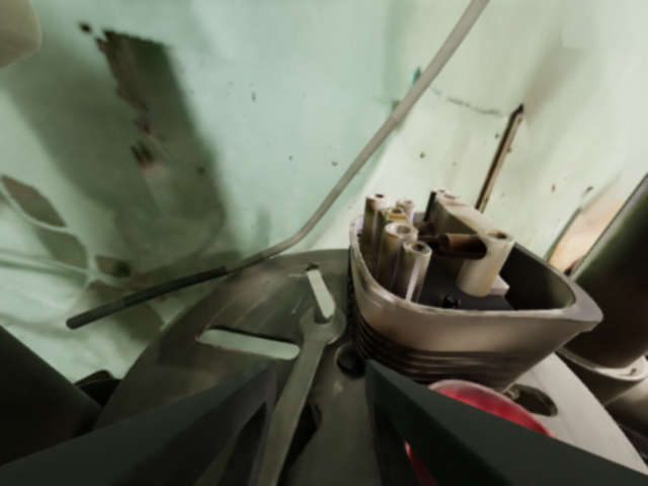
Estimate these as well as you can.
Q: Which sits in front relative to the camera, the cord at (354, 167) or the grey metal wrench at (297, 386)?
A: The grey metal wrench, I think.
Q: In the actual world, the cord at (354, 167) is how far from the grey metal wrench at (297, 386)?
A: It's about 16.8 centimeters.
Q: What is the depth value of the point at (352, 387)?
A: Looks like 12.4 centimeters.
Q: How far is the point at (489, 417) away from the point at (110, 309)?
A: Approximately 22.1 centimeters.
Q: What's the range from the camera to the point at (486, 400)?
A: Close to 9.9 centimeters.
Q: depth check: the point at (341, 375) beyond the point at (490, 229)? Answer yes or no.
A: Yes
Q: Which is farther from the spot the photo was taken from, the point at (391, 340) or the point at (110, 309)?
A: That's the point at (110, 309).
